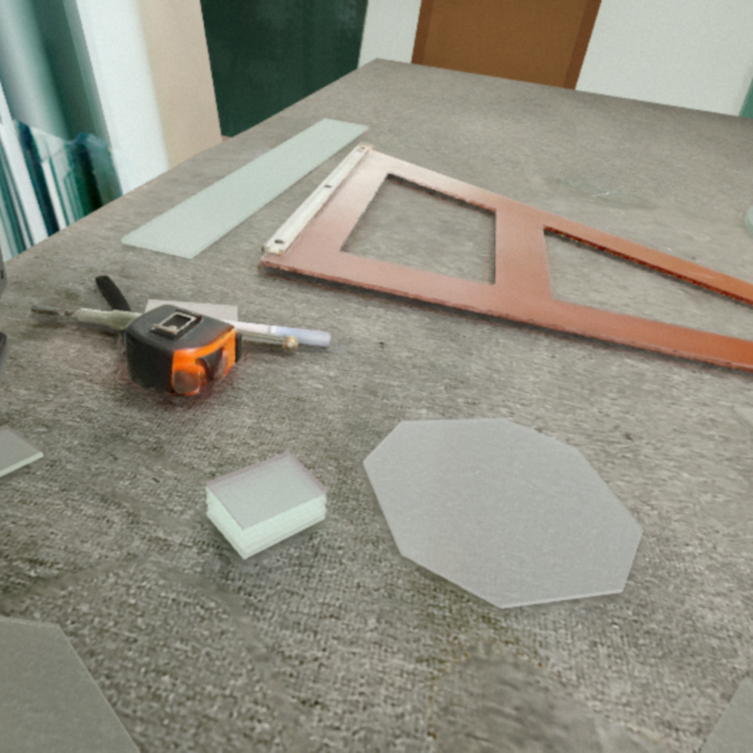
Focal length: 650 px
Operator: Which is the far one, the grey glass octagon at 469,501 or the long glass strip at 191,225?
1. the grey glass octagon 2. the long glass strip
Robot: 2. the long glass strip
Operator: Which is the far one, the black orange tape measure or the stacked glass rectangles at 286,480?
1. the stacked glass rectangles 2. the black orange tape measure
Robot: 2. the black orange tape measure
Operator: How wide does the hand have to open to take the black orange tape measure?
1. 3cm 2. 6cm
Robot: 2. 6cm
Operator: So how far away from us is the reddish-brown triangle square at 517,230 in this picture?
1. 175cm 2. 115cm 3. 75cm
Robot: 3. 75cm
